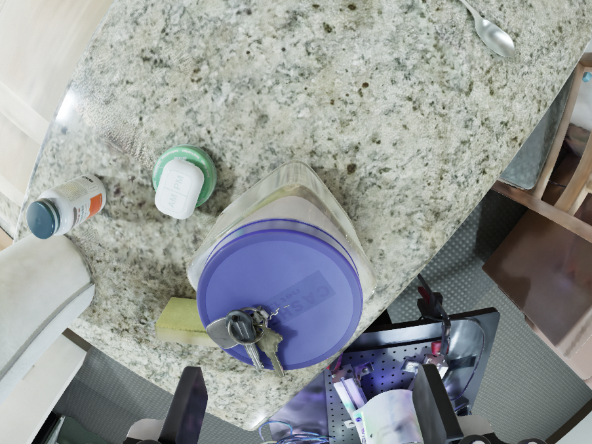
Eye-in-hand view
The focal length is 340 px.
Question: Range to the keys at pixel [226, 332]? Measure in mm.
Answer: Around 225 millimeters

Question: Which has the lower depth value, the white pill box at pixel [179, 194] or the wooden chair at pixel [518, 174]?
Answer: The white pill box

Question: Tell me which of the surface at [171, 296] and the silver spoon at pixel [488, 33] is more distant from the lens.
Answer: The surface at [171, 296]

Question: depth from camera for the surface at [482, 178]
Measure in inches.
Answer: Around 14 inches

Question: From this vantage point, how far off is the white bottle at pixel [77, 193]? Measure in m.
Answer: Around 0.31 meters

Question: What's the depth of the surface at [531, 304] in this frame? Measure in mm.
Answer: Around 1007 millimeters

